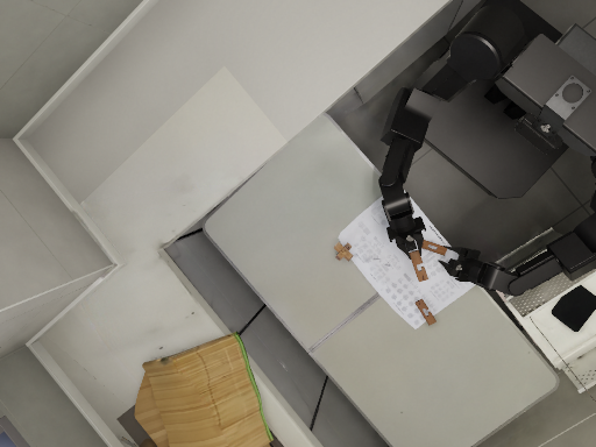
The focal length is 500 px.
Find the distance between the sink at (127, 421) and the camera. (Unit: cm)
178 cm
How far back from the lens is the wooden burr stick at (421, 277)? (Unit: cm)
142 cm
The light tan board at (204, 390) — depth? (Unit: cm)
163 cm
